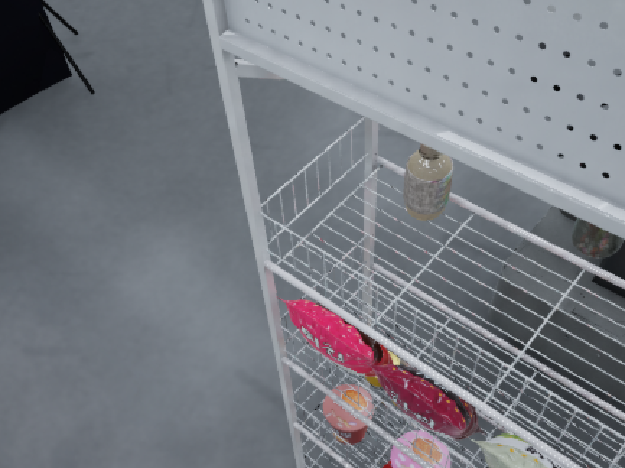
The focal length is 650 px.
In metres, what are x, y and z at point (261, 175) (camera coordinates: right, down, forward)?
(-0.177, -0.202, 2.251)

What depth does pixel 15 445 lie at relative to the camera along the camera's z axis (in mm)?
1624

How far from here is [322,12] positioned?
0.531m

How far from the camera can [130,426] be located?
164.7cm

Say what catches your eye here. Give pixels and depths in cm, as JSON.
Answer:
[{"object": "beige bottle", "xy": [422, 182], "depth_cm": 86.4}]

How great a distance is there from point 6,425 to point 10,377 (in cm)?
14.8

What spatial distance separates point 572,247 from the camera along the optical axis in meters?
1.650

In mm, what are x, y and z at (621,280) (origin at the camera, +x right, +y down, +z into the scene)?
(387, 60, 834)

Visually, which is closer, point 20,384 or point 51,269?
point 20,384

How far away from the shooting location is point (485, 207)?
2.101 metres

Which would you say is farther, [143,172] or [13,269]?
[143,172]

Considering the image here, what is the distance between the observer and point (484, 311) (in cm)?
184.0

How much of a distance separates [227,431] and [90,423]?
1.219 ft

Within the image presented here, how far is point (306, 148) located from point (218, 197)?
0.375 m

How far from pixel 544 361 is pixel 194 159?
1343 mm

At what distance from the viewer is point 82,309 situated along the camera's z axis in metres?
1.906

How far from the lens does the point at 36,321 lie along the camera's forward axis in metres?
1.885

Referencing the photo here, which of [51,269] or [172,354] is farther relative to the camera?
[51,269]
